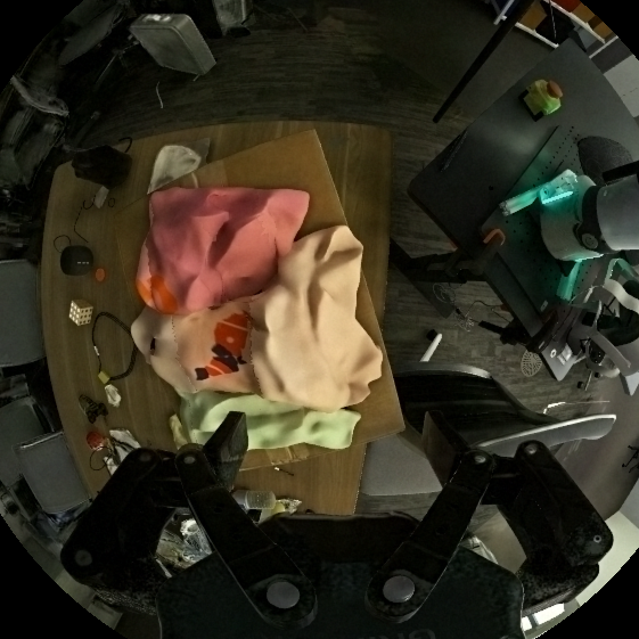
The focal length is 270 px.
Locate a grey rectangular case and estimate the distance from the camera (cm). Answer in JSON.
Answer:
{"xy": [186, 49], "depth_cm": 83.0}

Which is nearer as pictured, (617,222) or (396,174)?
(617,222)

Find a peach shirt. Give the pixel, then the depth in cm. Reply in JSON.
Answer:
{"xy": [284, 340], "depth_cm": 28.2}

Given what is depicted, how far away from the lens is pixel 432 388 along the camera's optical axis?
774mm

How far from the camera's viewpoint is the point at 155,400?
663 mm

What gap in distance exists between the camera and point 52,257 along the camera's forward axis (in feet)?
2.000

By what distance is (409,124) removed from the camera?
1.144 m

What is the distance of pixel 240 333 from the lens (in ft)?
0.946

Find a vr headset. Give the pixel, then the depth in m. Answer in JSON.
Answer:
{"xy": [631, 353], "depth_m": 0.242}

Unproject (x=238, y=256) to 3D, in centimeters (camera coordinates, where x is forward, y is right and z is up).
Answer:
(29.8, -9.4, 7.2)

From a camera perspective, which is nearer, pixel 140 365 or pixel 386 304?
pixel 140 365

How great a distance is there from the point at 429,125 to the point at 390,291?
0.980 meters

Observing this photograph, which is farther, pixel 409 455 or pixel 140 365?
pixel 409 455

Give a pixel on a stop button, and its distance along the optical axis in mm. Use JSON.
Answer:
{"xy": [539, 108], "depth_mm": 324}

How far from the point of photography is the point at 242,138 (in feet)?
1.789

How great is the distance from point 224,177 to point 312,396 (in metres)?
0.307

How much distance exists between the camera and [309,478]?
26.89 inches

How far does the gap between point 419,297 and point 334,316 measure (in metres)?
1.105

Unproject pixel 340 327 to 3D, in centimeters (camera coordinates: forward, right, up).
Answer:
(31.5, 2.4, -0.9)

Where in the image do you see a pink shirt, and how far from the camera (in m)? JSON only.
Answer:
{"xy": [245, 237], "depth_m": 0.281}

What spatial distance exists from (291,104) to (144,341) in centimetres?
145.1

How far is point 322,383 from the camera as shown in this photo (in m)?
0.291
